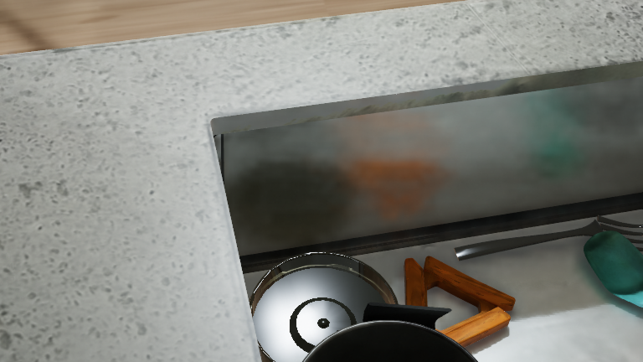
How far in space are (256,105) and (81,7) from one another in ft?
4.80

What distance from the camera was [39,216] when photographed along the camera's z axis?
1.887ft

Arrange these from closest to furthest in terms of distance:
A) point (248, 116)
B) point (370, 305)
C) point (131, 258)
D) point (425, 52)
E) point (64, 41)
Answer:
point (370, 305) → point (131, 258) → point (248, 116) → point (425, 52) → point (64, 41)

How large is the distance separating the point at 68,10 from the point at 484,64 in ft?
4.86

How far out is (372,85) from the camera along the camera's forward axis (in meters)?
0.66

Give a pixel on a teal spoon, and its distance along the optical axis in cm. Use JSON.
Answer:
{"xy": [627, 277], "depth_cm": 75.2}

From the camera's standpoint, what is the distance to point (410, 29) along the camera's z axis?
27.37 inches

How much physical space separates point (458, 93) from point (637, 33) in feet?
0.47

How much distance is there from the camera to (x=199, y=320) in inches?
21.03

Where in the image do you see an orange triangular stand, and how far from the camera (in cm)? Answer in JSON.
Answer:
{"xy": [493, 302], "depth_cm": 72.3}

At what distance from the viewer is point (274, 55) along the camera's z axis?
0.67m

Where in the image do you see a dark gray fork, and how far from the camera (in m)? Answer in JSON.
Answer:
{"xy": [484, 249], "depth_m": 0.760}

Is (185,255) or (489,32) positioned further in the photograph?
(489,32)

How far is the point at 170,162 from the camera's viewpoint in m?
0.61

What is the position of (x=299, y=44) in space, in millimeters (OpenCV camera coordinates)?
(-15, -93, 680)

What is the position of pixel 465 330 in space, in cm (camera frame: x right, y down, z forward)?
(10.3, 10.6, 70.6)

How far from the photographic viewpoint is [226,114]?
0.64 meters

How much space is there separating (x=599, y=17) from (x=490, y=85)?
11.1cm

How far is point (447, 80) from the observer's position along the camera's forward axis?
664mm

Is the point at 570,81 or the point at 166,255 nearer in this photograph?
the point at 166,255
